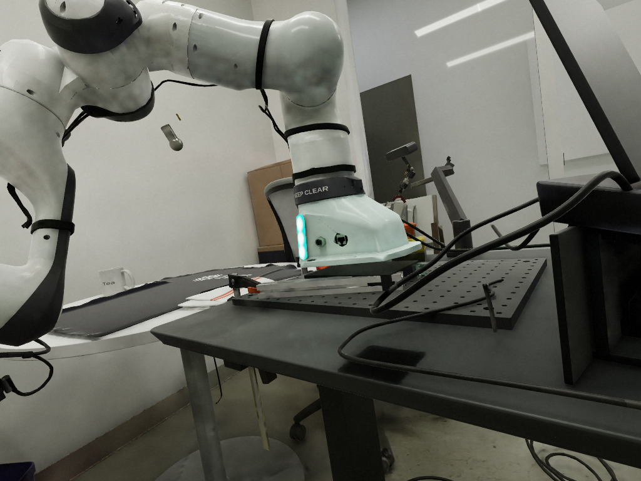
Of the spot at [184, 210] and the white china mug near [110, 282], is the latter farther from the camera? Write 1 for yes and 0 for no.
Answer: 0
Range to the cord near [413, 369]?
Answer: 0.239 m
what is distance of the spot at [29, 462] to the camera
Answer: 0.904 m
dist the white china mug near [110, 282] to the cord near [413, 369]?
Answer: 1.295 m
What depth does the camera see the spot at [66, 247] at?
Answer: 0.476 m
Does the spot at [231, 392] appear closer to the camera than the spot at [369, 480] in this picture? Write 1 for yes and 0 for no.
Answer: 0
